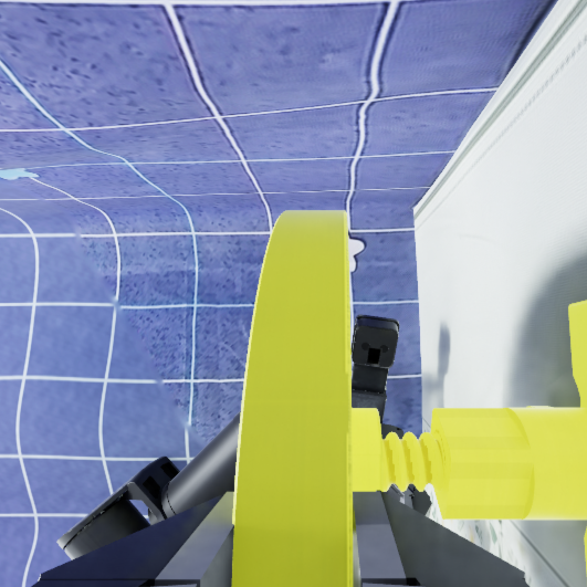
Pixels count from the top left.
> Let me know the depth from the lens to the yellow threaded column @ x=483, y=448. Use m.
It's roughly 0.142m from the lens.
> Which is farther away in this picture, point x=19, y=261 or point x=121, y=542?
Probably point x=19, y=261.
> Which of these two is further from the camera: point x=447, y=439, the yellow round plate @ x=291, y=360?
Point x=447, y=439, by depth.
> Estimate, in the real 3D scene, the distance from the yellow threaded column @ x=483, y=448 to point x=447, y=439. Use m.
Roughly 0.013m.
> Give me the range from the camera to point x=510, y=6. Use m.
Roughly 0.213m from the viewpoint.
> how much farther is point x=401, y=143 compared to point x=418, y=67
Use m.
About 0.127m.
